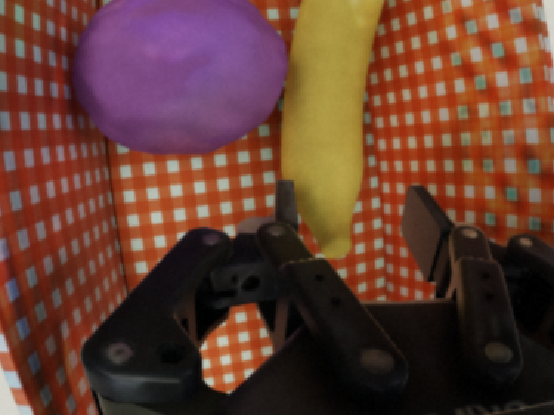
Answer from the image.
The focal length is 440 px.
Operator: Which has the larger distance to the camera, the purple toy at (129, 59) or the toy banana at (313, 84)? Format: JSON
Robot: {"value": "toy banana"}
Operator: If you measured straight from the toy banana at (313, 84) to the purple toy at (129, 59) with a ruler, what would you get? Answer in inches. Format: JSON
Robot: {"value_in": 3.0}
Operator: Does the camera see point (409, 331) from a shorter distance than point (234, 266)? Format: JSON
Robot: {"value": true}
